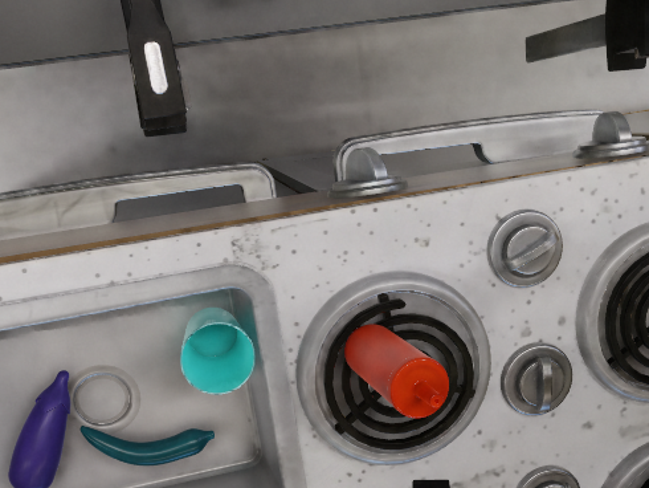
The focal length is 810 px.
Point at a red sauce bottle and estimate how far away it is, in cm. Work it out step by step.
Pixel: (400, 386)
Endpoints: (377, 391), (415, 348)
Apparent size = sqrt((415 - 377)^2 + (391 - 348)^2) = 57 px
Real size: about 3.3 cm
Distance from the camera = focal length * real size / apparent size = 810 * 3.3 / 57 = 46.9 cm
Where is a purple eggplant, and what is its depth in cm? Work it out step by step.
Pixel: (40, 460)
Endpoints: (24, 425), (64, 438)
Apparent size = sqrt((64 - 24)^2 + (438 - 425)^2) = 42 px
Real size: about 2.8 cm
Distance from the camera = focal length * real size / apparent size = 810 * 2.8 / 42 = 54.0 cm
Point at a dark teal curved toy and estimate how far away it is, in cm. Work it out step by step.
Pixel: (134, 450)
Endpoints: (91, 445), (203, 447)
Apparent size = sqrt((203 - 91)^2 + (447 - 445)^2) = 112 px
Real size: about 7.8 cm
Distance from the camera = focal length * real size / apparent size = 810 * 7.8 / 112 = 56.4 cm
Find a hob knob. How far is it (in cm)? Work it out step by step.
Pixel: (537, 386)
Endpoints: (525, 401), (556, 361)
Apparent size = sqrt((556 - 525)^2 + (401 - 361)^2) = 51 px
Real size: about 3.5 cm
Distance from the camera = focal length * real size / apparent size = 810 * 3.5 / 51 = 55.6 cm
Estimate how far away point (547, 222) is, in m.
0.549
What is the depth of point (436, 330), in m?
0.548
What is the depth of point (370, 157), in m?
0.558
